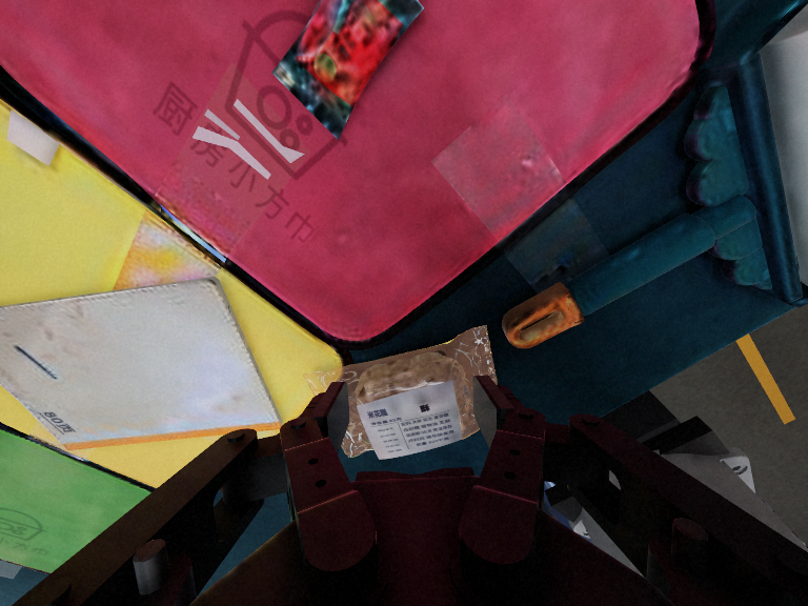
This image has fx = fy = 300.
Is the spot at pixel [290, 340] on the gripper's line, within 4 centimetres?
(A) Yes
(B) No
(B)
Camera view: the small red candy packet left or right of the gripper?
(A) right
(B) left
(B)
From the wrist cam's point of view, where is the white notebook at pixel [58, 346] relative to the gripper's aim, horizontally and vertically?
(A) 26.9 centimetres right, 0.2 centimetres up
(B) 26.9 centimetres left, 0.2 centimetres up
(B)
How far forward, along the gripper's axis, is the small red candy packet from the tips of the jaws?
1.9 centimetres.
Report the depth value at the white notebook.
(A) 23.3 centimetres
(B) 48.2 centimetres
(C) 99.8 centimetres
(A)
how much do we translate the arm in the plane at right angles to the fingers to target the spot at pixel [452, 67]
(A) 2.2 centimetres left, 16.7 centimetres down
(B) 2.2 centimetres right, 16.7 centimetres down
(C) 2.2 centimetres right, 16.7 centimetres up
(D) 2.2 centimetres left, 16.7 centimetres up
(C)
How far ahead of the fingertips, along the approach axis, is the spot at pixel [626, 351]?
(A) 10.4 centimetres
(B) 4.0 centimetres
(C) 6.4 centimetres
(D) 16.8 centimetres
(A)
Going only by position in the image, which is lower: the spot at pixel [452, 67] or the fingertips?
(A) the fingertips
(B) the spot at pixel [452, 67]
(A)
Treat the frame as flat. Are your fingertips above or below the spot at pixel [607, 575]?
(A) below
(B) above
(B)
